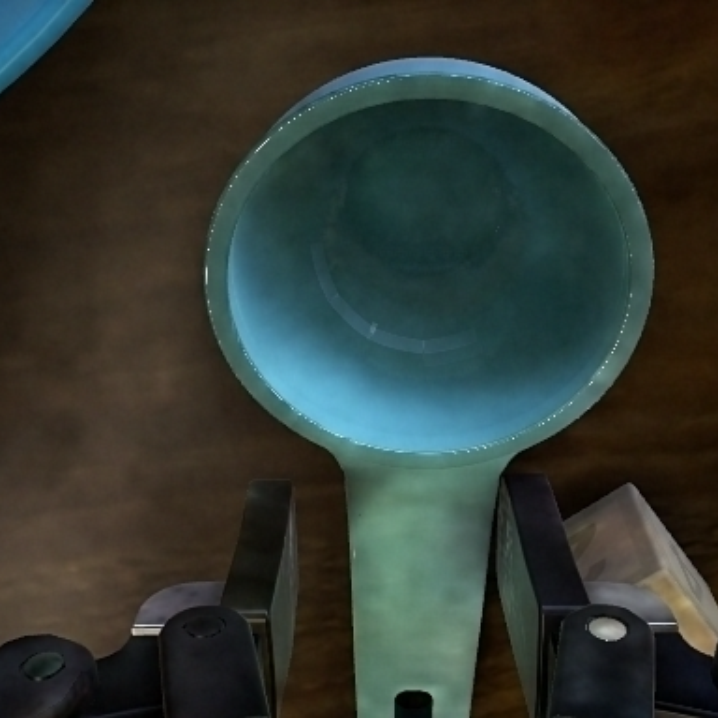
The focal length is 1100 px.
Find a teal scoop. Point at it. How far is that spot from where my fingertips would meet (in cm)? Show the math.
Where the fingertips would meet: pixel (398, 527), depth ≈ 18.6 cm
Teal scoop: pixel (359, 315), depth ≈ 18.7 cm
Ahead = object depth - fingertip depth = 18.7 - 18.6 = 0.1 cm
Right of the fingertips ≈ -0.7 cm
Down from the fingertips ≈ -3.6 cm
Straight-line distance = √(ahead² + right² + down²) = √(0.1² + (-0.7)² + (-3.6)²) = 3.7 cm
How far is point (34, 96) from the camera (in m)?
0.179
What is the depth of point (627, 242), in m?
0.151
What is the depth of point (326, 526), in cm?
21.1
